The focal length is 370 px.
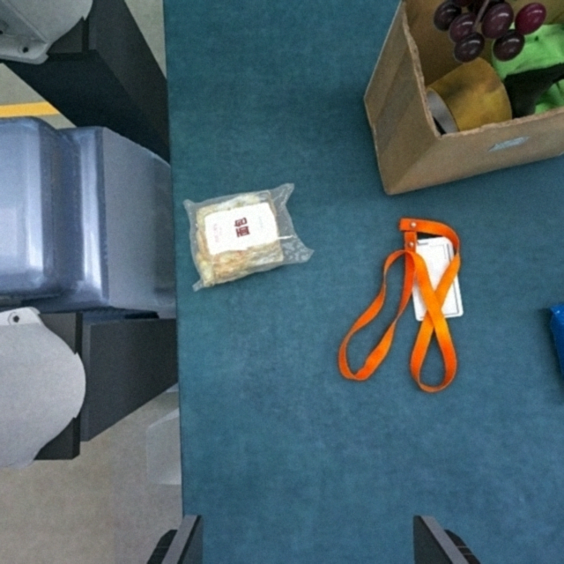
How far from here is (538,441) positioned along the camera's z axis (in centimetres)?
43.7

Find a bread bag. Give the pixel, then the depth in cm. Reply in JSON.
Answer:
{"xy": [270, 236], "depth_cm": 40.2}

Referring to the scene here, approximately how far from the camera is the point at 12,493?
46.16 inches

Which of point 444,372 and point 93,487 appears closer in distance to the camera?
point 444,372

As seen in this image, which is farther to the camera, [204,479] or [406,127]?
[204,479]

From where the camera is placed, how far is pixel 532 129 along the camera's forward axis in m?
0.338

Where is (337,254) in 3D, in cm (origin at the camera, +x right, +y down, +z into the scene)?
(6.9, -3.4, 45.7)

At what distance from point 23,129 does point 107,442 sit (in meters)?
1.041

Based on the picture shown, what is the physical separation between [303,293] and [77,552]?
4.182 feet

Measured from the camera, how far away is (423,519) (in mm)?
144

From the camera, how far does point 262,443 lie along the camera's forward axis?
1.450 feet

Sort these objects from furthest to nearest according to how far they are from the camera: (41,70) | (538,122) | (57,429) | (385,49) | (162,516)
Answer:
(162,516)
(41,70)
(57,429)
(385,49)
(538,122)

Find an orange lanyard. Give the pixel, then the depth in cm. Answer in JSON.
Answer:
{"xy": [431, 304], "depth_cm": 43.9}

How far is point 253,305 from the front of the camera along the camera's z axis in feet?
1.491

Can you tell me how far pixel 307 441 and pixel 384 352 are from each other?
0.462ft

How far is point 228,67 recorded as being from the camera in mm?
478

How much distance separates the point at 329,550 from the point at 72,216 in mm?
528

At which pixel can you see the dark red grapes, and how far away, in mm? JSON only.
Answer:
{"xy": [460, 25], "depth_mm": 256}

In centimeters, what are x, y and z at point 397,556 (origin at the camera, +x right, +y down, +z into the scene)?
(13.5, 31.9, 43.0)

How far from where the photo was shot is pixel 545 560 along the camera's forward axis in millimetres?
426
